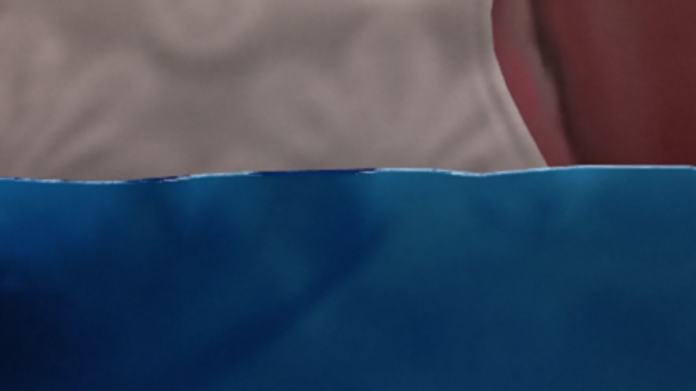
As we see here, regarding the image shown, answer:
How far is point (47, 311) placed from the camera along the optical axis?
0.20 m

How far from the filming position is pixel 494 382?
204 millimetres

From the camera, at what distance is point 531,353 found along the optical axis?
0.667ft

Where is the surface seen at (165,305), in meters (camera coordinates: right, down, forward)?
(-0.038, 0.023, 0.203)

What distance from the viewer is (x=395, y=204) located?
20.0 centimetres

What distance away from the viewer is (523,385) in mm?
204

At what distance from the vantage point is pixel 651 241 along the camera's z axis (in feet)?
0.66

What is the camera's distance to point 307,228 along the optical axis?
20.1 centimetres

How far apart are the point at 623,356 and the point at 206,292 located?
0.09m

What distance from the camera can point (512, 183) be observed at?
20.0cm

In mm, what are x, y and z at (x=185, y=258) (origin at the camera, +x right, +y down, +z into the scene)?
(-34, 13, 202)

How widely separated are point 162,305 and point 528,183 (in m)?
0.08

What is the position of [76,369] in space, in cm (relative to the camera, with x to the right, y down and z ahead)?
(-5.8, 3.7, 20.4)

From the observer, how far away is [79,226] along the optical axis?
0.20 meters

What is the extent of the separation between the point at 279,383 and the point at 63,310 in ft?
0.16

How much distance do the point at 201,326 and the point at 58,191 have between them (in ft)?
0.13

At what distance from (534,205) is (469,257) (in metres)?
0.02

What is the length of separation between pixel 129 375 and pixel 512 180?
90 mm
